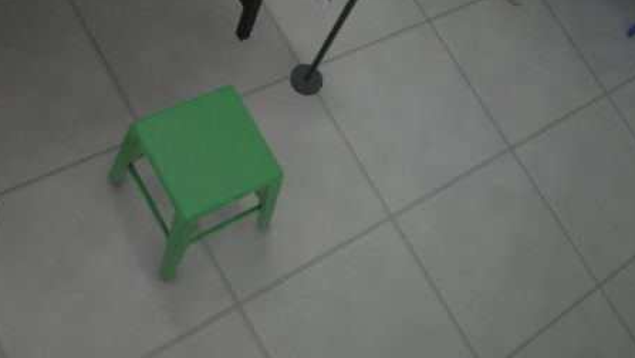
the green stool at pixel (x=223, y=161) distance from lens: 4.9 ft
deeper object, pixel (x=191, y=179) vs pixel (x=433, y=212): pixel (x=433, y=212)
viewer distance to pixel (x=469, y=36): 8.0 ft
